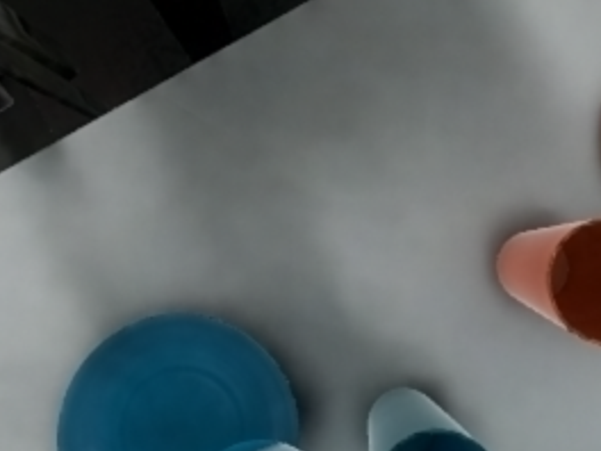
(1) Say how far the surface at (x=73, y=235) is from the small orange cup at (x=581, y=265). Measure in inches. Answer in a sentence.
Solution: I get 8.5 in.
(2) Distance from the surface at (x=235, y=199) to the surface at (x=135, y=383) (inches)? Tell me briefly.
Solution: roughly 3.5 in
(3) Report the depth value at the small orange cup at (x=581, y=265). Measure in inches. Tell me briefly.
Solution: Estimated at 7.6 in.
(4) What's the distance from my viewpoint to the surface at (x=235, y=199) (inches)? Tell me briefly.
Solution: Depth: 8.1 in.
(5) Estimate how far the surface at (x=392, y=176) lies from the surface at (x=456, y=192) in the physical scene. Measure in inches. Tell me briefly.
Solution: Approximately 1.1 in.
(6) The surface at (x=385, y=253) is less than 5 in from camera, true? Reply YES or NO.
Solution: NO
(7) distance camera the surface at (x=456, y=192)
Measure in inches. Tell me briefly.
Solution: 8.1 in.
(8) camera to the surface at (x=135, y=383) distance pls
Measure in inches. Tell me briefly.
Solution: Maybe 8.0 in.
